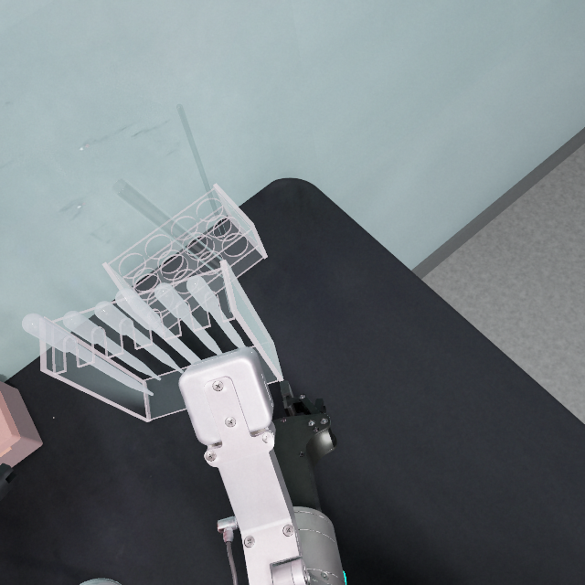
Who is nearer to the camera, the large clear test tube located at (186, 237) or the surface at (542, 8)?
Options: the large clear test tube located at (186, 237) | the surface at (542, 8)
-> the large clear test tube located at (186, 237)
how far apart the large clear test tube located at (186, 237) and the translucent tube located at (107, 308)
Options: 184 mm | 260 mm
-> 184 mm
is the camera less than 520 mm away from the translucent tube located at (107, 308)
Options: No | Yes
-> Yes
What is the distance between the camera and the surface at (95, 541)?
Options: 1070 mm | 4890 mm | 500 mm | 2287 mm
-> 500 mm
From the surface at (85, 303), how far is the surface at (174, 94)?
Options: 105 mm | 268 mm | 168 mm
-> 268 mm
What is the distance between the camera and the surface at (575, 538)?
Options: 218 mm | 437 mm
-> 437 mm
